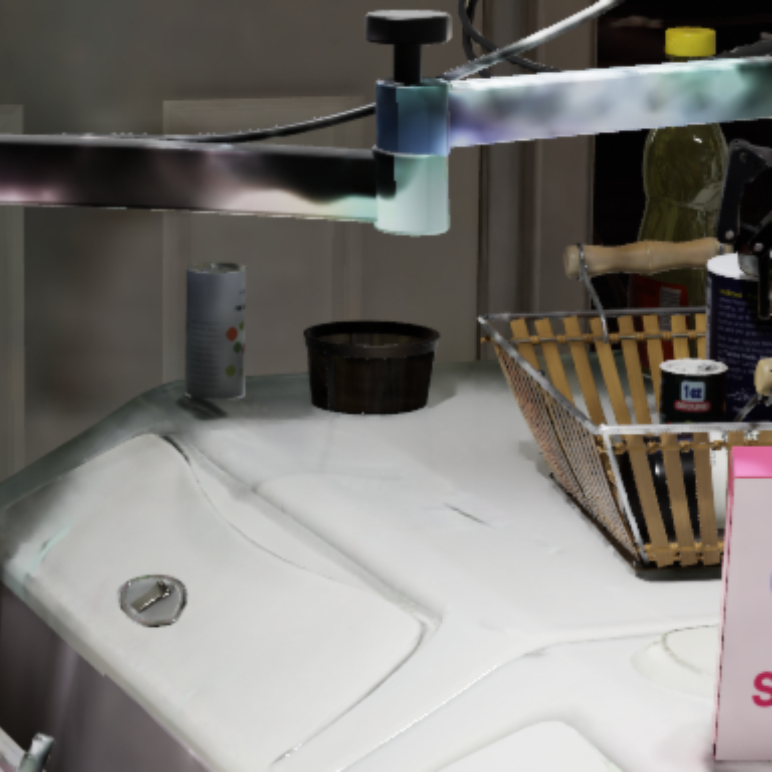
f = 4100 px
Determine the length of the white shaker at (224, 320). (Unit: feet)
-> 0.3 feet.
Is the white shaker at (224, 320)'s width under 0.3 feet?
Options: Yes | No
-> Yes
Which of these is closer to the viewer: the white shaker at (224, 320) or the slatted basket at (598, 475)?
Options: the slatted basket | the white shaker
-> the slatted basket
